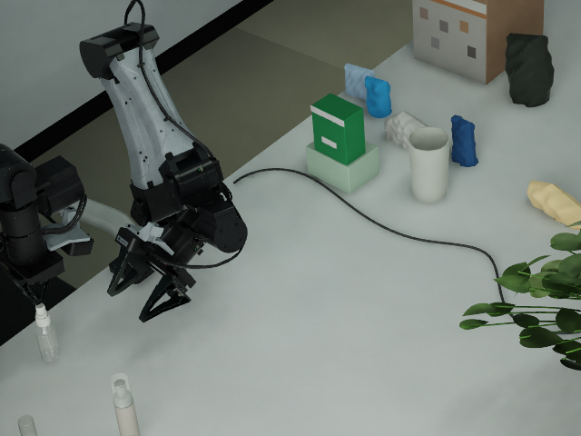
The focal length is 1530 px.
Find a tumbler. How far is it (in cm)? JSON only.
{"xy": [428, 163], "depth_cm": 261.5}
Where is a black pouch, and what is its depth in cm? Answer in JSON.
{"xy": [526, 56], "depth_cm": 281.3}
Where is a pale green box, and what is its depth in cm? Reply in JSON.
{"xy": [345, 182], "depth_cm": 269.7}
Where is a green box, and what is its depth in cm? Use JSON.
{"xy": [339, 126], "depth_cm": 263.2}
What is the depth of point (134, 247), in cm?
230.8
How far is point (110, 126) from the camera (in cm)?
423.1
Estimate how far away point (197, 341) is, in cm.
243.9
